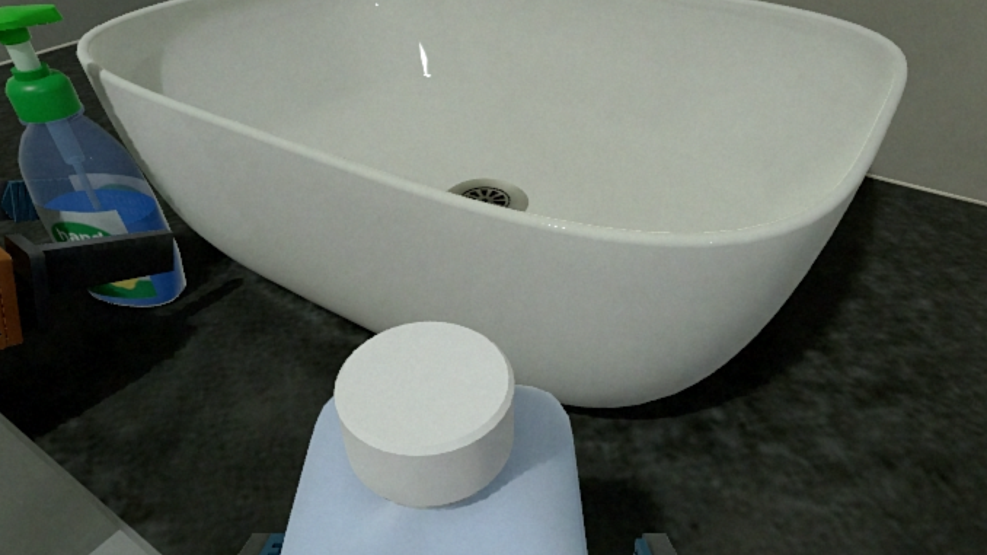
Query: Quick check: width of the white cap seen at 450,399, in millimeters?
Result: 31
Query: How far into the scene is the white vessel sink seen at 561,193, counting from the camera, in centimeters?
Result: 44.9
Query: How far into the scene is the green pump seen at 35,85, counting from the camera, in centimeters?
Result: 29.6
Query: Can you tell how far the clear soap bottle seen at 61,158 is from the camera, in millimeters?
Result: 314
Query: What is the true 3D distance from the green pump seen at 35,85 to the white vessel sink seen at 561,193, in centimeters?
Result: 31.5
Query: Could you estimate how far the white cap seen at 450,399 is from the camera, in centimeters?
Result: 10.8
